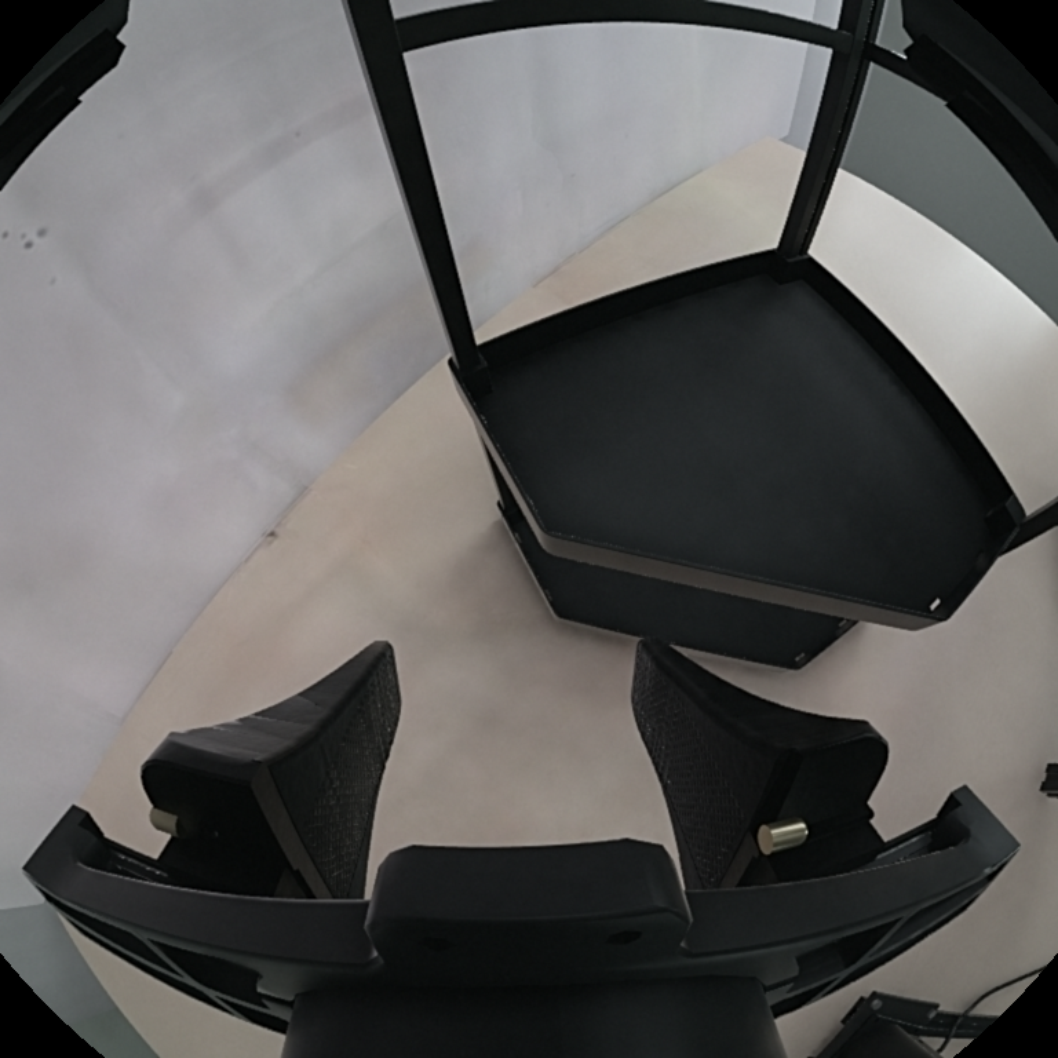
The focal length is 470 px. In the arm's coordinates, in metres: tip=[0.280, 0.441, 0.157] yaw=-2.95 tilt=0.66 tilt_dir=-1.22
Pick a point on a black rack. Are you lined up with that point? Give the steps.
Black rack: at (690, 478)
Where the gripper would land, going straight down: (549, 692)
Gap right in the picture: about 0.067 m
Gap up in the picture: about 0.077 m
Picture right, in the arm's axes = (cos(yaw), sin(yaw)) = (cos(-2.95), sin(-2.95)) = (-0.982, -0.190)
Picture up, in the arm's axes = (-sin(yaw), cos(yaw)) = (0.190, -0.982)
Move = gap right * picture right + gap up * picture up = 0.067 * (-0.982, -0.190) + 0.077 * (0.190, -0.982) = (-0.051, -0.088) m
Goal = tip + move = (0.280, 0.441) + (-0.051, -0.088) = (0.229, 0.353) m
Length of the move = sqrt((-0.051)^2 + (-0.088)^2) = 0.102 m
Lined up (within 0.02 m)? 0.102 >= 0.02, so no
